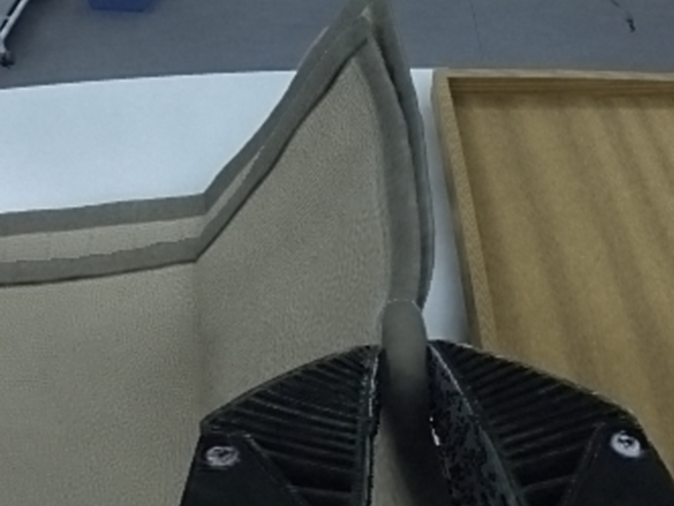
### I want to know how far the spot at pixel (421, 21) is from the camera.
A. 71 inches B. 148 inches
A

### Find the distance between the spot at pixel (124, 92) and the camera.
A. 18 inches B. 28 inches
A

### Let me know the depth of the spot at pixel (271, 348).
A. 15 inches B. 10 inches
B

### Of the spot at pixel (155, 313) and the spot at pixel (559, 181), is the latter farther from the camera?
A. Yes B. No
A

